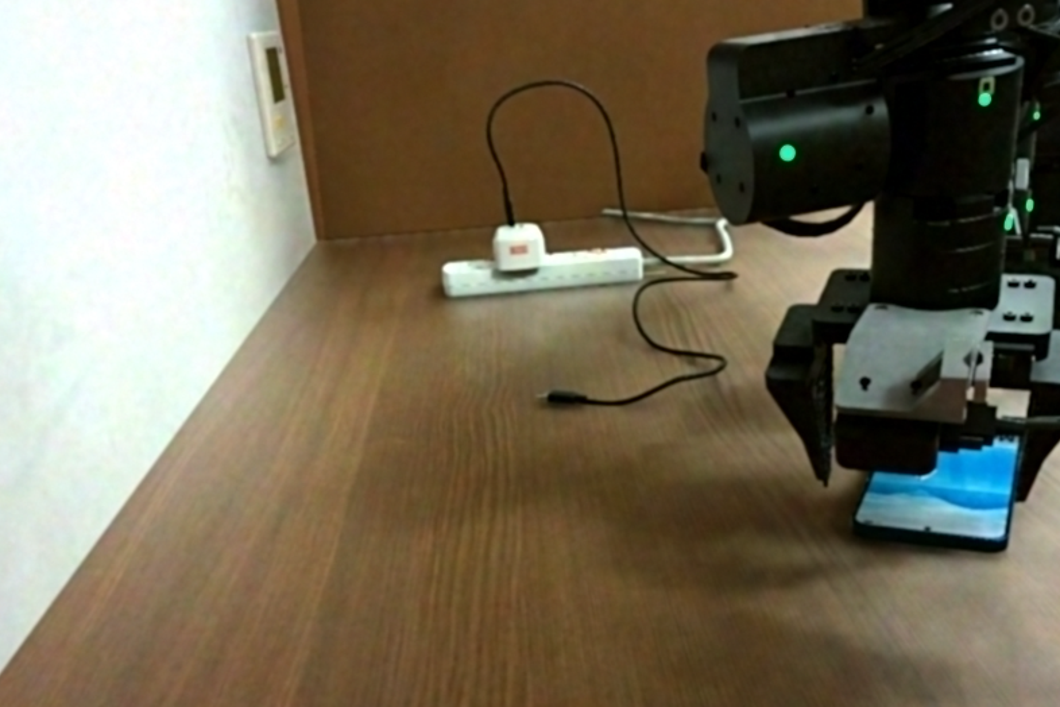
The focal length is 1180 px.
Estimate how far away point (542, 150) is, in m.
1.536
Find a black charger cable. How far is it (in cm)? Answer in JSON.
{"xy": [714, 355], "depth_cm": 89.7}
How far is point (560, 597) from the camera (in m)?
0.576
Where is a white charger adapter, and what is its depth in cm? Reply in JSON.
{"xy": [529, 255], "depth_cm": 117.0}
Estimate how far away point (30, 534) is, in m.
0.600
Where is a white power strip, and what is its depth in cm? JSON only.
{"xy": [607, 267], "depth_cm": 119.4}
